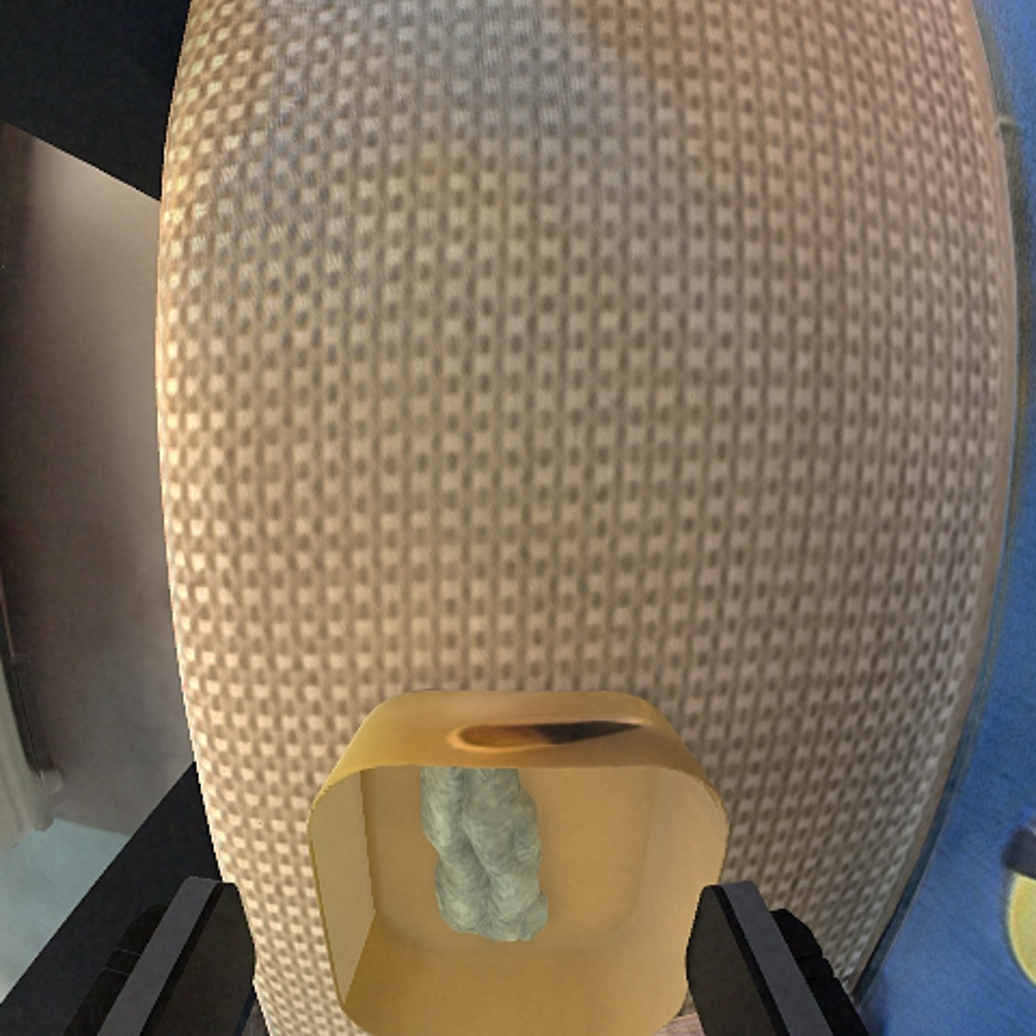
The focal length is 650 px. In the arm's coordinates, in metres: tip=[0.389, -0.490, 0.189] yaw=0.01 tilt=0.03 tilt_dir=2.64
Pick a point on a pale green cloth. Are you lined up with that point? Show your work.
Pale green cloth: at (482, 801)
Where the gripper would land: (493, 564)
Offset right in the picture ≈ -0.005 m
Offset up in the picture ≈ -0.112 m
Picture right, in the arm's axes = (cos(yaw), sin(yaw)) = (cos(0.01), sin(0.01)) = (1.000, 0.010)
Picture up, in the arm's axes = (-sin(yaw), cos(yaw)) = (-0.010, 1.000)
Move = offset right * picture right + offset up * picture up = -0.005 * (1.000, 0.010) + (-0.112) * (-0.010, 1.000) = (-0.004, -0.112) m
Target = tip + move = (0.389, -0.490) + (-0.004, -0.112) = (0.385, -0.602) m
Length of the move = sqrt((-0.004)^2 + (-0.112)^2) = 0.112 m
Lined up (within 0.02 m)? 0.112 >= 0.02, so no
